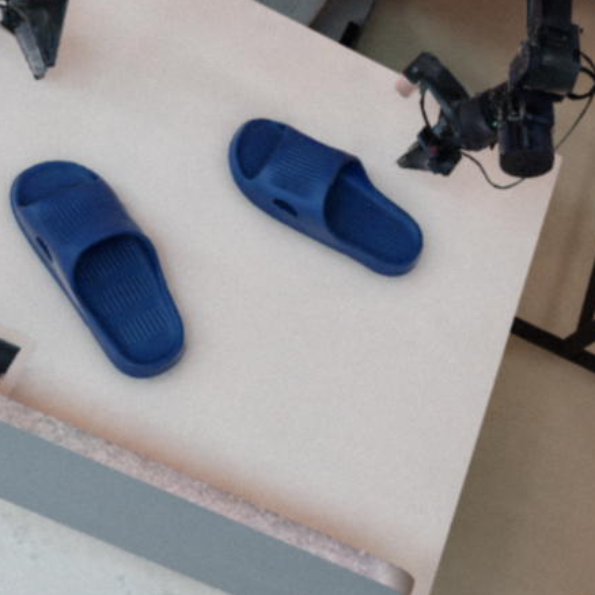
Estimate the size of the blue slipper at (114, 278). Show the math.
Real span ≈ 28.4 cm
Opposite edges: (36, 164), (174, 365)
Span in the image = √((174 − 36)² + (365 − 164)²) = 244 px
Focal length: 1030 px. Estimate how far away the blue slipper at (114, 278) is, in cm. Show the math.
Distance = focal length × real span ÷ span in the image = 1030 × 28.4 ÷ 244 = 119.9 cm
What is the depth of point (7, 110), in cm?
124.3
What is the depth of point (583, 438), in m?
2.142
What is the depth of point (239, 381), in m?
1.196
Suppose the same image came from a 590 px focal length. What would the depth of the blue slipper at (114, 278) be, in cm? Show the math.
Distance = focal length × real span ÷ span in the image = 590 × 28.4 ÷ 244 = 68.7 cm
